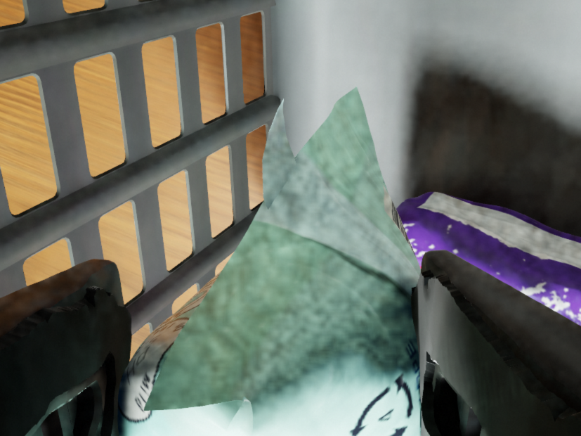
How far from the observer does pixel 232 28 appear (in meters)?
0.192

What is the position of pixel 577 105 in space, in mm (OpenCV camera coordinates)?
(86, -34, 199)

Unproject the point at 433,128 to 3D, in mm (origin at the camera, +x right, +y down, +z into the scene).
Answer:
(47, -29, 220)

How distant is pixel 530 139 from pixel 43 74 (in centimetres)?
14.5

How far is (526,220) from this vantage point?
0.630 feet

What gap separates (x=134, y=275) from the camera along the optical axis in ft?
1.120

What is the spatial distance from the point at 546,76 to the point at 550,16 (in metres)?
0.017

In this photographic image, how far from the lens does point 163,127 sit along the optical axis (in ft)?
0.975

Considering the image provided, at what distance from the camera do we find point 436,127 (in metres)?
0.219

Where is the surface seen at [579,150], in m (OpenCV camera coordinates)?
(0.089, -0.021, 0.204)

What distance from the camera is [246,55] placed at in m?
0.267

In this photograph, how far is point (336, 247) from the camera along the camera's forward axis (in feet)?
0.253

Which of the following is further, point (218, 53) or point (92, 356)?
point (218, 53)

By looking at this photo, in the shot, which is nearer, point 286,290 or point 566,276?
point 286,290

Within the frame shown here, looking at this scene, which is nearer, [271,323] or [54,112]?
[271,323]

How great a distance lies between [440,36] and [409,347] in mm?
156

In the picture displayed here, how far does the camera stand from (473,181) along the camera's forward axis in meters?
0.222

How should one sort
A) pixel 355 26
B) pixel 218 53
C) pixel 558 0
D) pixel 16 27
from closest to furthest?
1. pixel 16 27
2. pixel 558 0
3. pixel 355 26
4. pixel 218 53

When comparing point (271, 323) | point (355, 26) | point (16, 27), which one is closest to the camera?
point (271, 323)

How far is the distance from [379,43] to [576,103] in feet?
0.207

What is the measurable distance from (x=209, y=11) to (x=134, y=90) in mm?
35

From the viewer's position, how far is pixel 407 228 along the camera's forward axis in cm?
18.1

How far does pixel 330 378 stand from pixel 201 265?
0.140 meters
